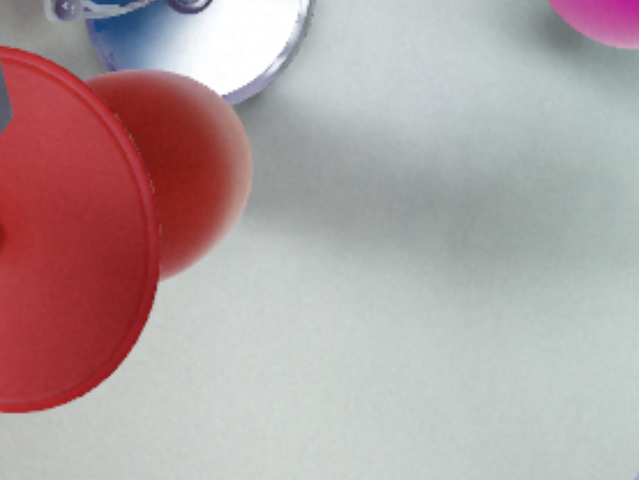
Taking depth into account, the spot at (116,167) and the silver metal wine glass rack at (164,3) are 30.9 centimetres apart.
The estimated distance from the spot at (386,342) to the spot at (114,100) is 29.2 centimetres.
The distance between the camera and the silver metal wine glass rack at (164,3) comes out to 40.6 centimetres.
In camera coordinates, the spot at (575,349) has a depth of 45.2 centimetres.
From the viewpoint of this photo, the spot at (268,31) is 40.4 centimetres away.
